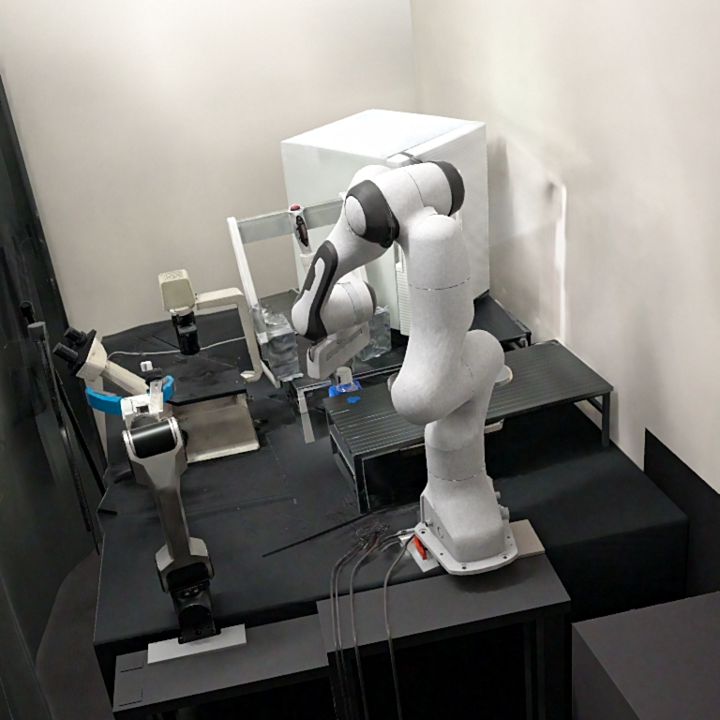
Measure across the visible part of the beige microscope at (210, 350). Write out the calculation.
Actual span ≈ 40.2 cm
Edges: (210, 291), (210, 458)
Span in pixels = 458 − 291 = 167 px
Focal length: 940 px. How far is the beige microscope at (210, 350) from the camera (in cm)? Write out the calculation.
Distance = focal length × actual span / span in pixels = 940 × 40.2 / 167 = 226.3 cm
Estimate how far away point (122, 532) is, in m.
2.01
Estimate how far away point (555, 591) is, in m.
1.72
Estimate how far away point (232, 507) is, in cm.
204.3
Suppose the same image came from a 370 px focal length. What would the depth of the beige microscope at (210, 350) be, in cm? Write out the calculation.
Distance = focal length × actual span / span in pixels = 370 × 40.2 / 167 = 89.1 cm
